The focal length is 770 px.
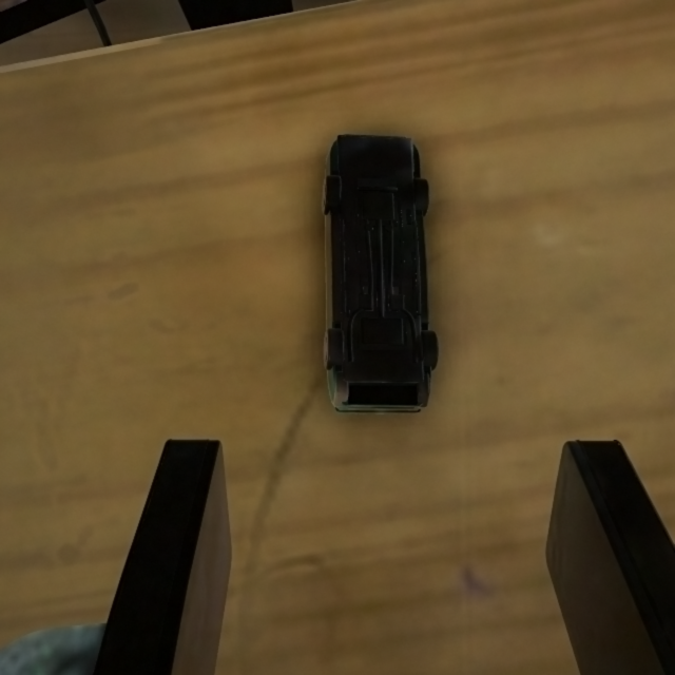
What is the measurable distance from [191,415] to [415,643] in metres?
0.082

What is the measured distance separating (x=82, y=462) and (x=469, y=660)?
11.2cm

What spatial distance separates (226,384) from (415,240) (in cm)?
6.2

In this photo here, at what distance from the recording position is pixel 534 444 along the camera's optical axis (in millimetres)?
200

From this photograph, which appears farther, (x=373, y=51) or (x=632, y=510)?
(x=373, y=51)

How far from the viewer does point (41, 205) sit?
0.210m

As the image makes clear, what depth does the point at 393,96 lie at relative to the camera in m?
0.210

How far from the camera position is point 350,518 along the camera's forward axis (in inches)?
7.88

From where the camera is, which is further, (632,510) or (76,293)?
(76,293)

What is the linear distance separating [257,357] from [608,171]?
0.105 m

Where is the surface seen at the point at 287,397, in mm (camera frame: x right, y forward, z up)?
(-13, 203, -16)

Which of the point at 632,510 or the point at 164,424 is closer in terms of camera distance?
the point at 632,510

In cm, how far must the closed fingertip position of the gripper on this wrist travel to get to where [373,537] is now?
10.0

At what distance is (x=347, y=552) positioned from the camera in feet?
0.654

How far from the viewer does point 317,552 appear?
200 millimetres

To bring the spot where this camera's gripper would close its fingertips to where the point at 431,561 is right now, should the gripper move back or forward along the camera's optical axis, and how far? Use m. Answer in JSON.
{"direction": "forward", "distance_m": 0.094}

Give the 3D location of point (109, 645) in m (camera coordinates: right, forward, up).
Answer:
(-0.020, 0.069, -0.028)

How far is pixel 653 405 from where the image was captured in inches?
7.88

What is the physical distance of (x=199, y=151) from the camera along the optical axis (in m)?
0.210

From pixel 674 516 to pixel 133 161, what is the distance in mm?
170

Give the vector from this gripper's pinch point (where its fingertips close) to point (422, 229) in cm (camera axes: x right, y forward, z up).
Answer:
(1.4, 8.6, 4.7)

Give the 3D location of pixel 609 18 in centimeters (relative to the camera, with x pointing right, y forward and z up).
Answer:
(7.4, 21.0, 8.6)

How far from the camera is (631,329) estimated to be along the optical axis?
20.2cm

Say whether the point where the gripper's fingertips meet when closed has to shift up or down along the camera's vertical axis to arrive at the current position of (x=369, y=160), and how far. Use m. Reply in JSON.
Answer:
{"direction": "up", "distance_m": 0.065}
